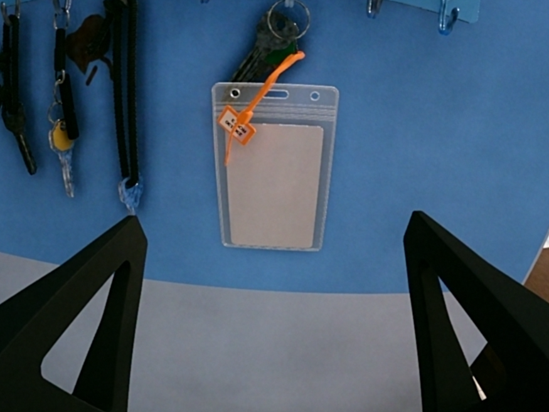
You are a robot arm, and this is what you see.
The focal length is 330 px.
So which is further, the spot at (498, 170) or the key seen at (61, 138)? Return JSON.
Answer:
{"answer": "spot at (498, 170)"}
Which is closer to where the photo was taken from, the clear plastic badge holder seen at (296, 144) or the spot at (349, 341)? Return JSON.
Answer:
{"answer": "clear plastic badge holder seen at (296, 144)"}
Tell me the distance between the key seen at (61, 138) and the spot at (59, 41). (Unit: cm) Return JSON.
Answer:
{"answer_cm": 5.9}
